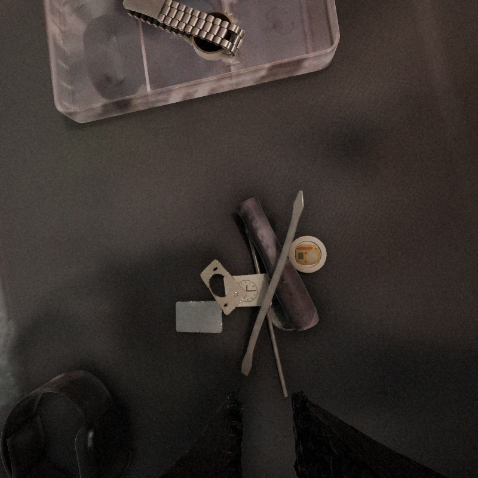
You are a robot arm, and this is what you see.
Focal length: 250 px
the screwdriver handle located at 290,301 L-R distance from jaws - right by 0.021 metres
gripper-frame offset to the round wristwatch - left by 0.024 metres, up by 0.174 metres, forward by 0.079 metres
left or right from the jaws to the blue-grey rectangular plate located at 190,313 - left
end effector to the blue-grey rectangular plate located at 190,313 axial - 0.082 metres
